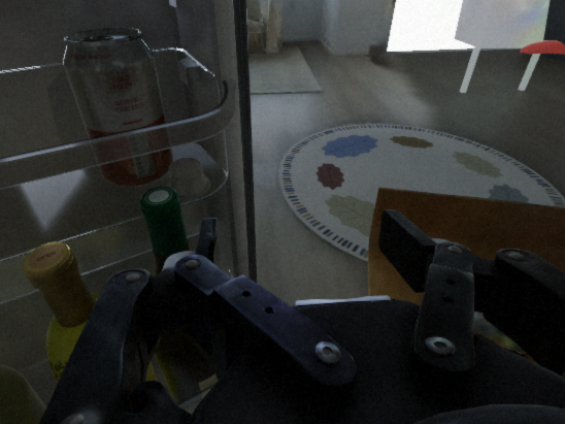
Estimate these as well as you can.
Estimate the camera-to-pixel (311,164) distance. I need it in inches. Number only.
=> 79.9
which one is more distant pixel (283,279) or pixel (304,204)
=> pixel (304,204)
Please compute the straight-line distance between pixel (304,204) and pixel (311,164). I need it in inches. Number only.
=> 16.0
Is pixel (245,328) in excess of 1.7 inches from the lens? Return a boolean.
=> true
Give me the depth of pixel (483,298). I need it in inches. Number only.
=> 5.0
